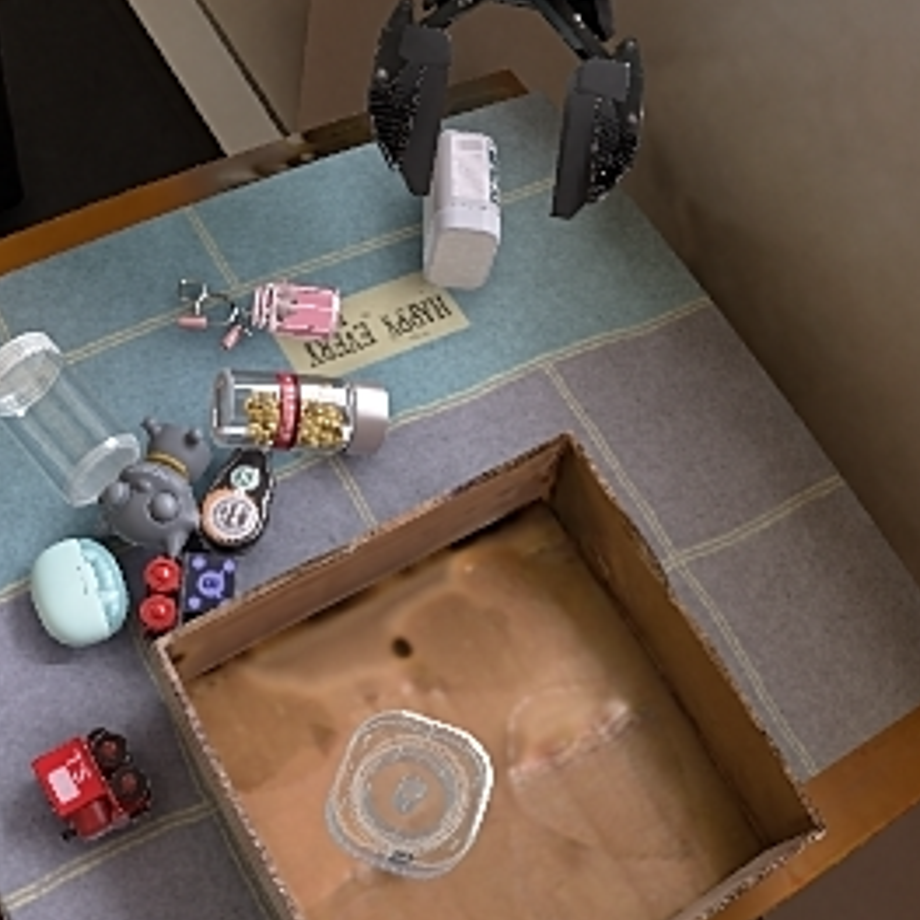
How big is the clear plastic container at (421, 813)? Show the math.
Real span ~ 7.7 cm
Edge pixels: (384, 870), (434, 721)
Span in the image = sqrt((434 - 384)**2 + (870 - 721)**2) = 157 px
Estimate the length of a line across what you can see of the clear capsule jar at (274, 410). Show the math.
Real span ~ 7.9 cm
Edge pixels: (210, 406), (352, 416)
Span in the image = sqrt((352 - 210)**2 + (416 - 406)**2) = 142 px
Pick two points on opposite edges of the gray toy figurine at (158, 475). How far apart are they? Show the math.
Real span ~ 7.0 cm
Edge pixels: (139, 545), (174, 423)
Span in the image = sqrt((174 - 139)**2 + (545 - 423)**2) = 127 px
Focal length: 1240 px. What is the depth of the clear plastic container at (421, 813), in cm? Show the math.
Distance = focal length * real span / span in the image = 1240 * 7.7 / 157 = 60.8 cm
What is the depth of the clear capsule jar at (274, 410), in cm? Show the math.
Distance = focal length * real span / span in the image = 1240 * 7.9 / 142 = 69.0 cm
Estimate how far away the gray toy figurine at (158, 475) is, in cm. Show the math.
Distance = focal length * real span / span in the image = 1240 * 7.0 / 127 = 68.3 cm
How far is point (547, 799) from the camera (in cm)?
62.6
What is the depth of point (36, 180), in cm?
115.8
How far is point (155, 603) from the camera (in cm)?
63.4
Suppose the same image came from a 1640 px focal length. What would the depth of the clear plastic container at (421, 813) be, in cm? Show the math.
Distance = focal length * real span / span in the image = 1640 * 7.7 / 157 = 80.4 cm
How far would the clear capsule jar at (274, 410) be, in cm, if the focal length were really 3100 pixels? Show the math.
Distance = focal length * real span / span in the image = 3100 * 7.9 / 142 = 172.5 cm
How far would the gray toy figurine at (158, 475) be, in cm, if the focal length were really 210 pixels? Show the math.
Distance = focal length * real span / span in the image = 210 * 7.0 / 127 = 11.6 cm
